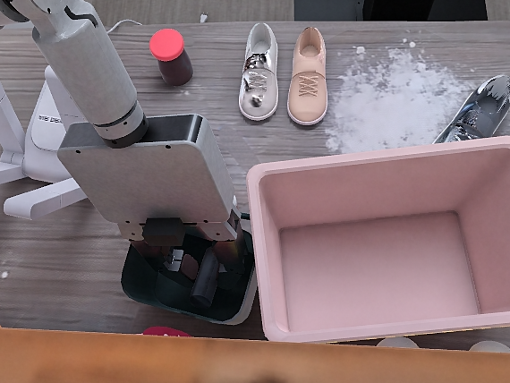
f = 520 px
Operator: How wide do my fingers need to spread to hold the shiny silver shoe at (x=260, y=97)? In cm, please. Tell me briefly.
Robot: The physical width of the shiny silver shoe at (x=260, y=97) comes out to 5.4 centimeters.
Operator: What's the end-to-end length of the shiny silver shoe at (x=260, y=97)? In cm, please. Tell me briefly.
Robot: From one end to the other, the shiny silver shoe at (x=260, y=97) is roughly 15.9 centimeters.
